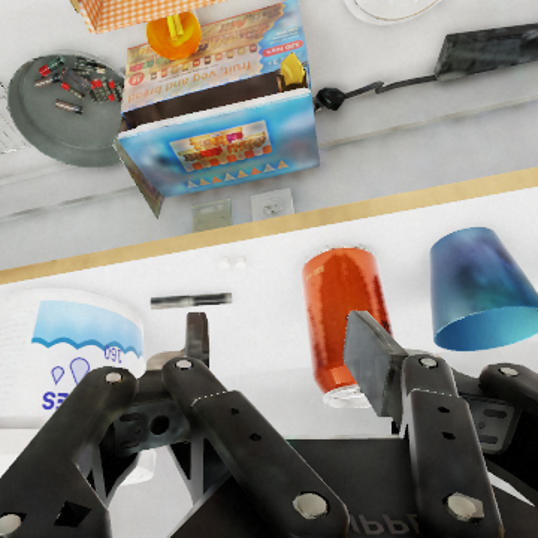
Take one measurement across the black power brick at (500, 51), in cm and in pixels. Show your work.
Real size ≈ 6.4 cm
Opposite edges: (496, 28), (503, 67)
Size in pixels = √((503 − 496)² + (67 − 28)²) = 40 px
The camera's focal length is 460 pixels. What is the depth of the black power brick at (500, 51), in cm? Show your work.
Depth = focal length × real size ÷ size in pixels = 460 × 6.4 ÷ 40 = 73.6 cm
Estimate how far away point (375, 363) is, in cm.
14.4
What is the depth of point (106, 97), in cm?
83.3
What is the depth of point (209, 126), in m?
0.644
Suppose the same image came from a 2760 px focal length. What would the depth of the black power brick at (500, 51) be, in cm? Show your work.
Depth = focal length × real size ÷ size in pixels = 2760 × 6.4 ÷ 40 = 441.6 cm
